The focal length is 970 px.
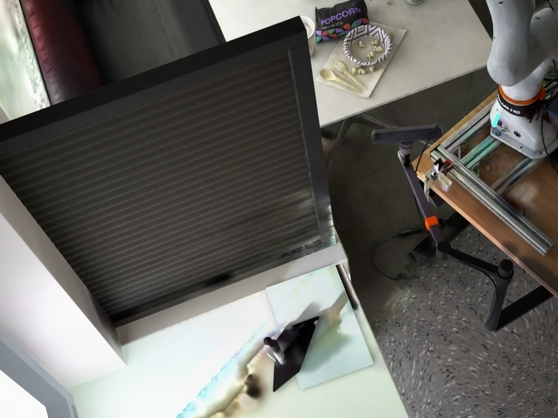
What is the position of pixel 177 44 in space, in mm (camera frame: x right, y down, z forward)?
(-363, -588, 3459)

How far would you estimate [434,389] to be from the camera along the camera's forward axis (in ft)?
10.79

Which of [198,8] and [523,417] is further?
[198,8]

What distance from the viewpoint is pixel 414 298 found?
3445mm

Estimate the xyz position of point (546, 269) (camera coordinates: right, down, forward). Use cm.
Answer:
(72.8, 16.5, 264.1)

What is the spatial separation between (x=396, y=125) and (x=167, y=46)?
2.941ft

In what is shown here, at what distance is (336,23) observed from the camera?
3.05 meters

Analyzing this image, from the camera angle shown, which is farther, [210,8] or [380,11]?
[210,8]

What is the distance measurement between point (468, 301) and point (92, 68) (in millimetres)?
1545

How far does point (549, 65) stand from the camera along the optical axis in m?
2.57

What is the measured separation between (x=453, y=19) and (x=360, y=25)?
29.5 centimetres

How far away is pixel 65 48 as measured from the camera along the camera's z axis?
10.438ft

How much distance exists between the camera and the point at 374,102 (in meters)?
2.96

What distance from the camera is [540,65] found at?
2.56 m

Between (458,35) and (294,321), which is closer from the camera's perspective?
(294,321)

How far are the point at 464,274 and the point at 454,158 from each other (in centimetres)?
79.2

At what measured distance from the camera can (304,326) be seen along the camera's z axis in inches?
100.88
